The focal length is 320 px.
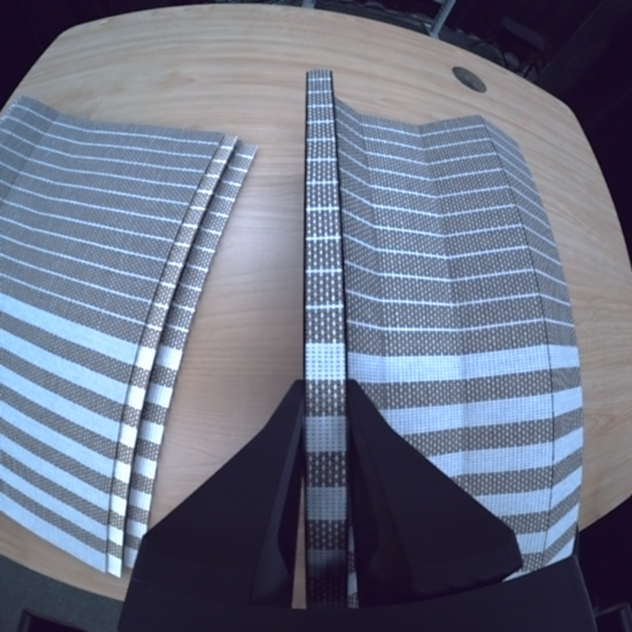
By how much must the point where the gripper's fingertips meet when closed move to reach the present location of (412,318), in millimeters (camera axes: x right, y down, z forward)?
(40, -25, 30)

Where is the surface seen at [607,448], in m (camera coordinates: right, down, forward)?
(0.310, 0.141, 0.215)

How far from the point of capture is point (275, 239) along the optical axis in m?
0.195

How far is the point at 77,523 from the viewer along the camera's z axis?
0.414ft

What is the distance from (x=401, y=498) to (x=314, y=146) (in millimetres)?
128

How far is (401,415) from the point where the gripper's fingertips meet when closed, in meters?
0.041

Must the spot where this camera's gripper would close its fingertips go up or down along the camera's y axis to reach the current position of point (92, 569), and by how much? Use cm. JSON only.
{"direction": "down", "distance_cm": 14.8}

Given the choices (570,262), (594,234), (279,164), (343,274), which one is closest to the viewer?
(343,274)

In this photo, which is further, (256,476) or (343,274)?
(343,274)

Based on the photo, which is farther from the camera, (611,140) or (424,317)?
(611,140)

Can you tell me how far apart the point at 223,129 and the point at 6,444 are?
27.5 cm

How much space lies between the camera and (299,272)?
193 mm

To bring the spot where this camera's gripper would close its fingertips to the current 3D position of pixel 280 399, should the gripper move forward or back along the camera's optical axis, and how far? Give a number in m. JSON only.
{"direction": "forward", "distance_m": 0.068}

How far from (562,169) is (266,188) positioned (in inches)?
13.98

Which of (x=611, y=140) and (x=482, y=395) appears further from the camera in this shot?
(x=611, y=140)

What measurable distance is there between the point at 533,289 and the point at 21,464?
0.314 m

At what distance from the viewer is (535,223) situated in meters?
0.146

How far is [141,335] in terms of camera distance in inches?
6.24

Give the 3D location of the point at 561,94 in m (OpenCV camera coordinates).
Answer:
(1.165, -1.052, 0.919)

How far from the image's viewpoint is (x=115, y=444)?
0.141 m

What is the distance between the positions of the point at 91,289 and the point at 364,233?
159 mm

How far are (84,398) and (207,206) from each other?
14.0 cm

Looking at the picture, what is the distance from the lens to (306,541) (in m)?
0.089

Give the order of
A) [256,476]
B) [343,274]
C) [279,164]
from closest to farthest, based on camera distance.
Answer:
[256,476] → [343,274] → [279,164]

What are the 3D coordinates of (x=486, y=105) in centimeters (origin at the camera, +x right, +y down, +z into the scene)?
(19.5, -24.0, 27.0)

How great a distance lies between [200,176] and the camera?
0.179 m

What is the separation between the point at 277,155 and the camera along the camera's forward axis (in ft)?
0.682
